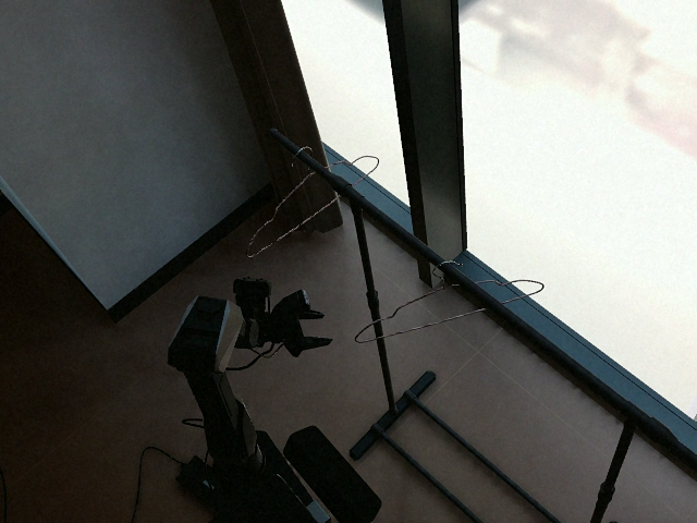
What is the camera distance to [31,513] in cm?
251.9

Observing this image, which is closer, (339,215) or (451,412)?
(451,412)

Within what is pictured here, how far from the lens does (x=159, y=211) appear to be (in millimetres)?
2709

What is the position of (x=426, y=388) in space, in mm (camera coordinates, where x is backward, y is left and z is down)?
(-2547, -249, 406)

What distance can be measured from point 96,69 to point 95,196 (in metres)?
0.43

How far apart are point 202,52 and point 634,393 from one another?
5.472ft

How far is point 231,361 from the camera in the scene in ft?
8.92

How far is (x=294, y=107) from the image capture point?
2.40 meters

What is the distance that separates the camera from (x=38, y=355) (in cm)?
284.5

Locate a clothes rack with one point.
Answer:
(647, 422)

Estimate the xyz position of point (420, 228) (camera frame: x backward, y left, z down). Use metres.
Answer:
(-2.493, -0.227, -0.104)

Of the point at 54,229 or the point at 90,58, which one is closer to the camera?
the point at 90,58

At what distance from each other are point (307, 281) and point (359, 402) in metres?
0.51

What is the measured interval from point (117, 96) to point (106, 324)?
3.039 ft

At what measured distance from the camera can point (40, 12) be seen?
6.581 ft

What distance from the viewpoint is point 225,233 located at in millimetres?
3013

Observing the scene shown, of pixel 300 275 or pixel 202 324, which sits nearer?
pixel 202 324

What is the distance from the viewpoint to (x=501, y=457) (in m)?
2.40
